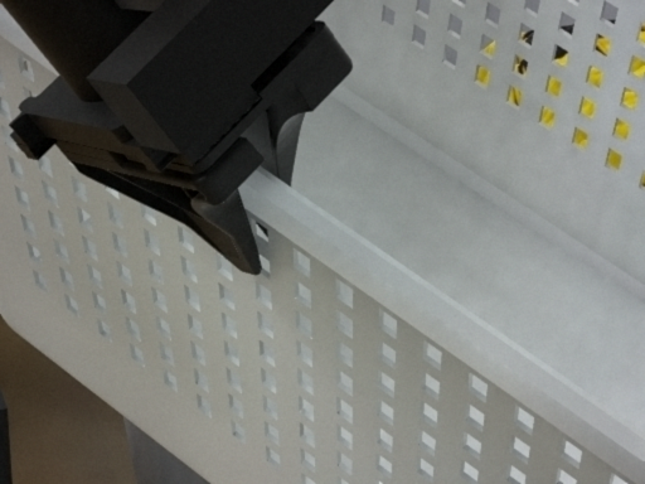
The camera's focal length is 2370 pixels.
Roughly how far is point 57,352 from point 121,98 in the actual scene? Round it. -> 15 inches
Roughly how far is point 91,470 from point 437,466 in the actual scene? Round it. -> 41 inches
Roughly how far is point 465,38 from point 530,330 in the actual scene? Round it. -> 5 inches
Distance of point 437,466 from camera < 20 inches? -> no
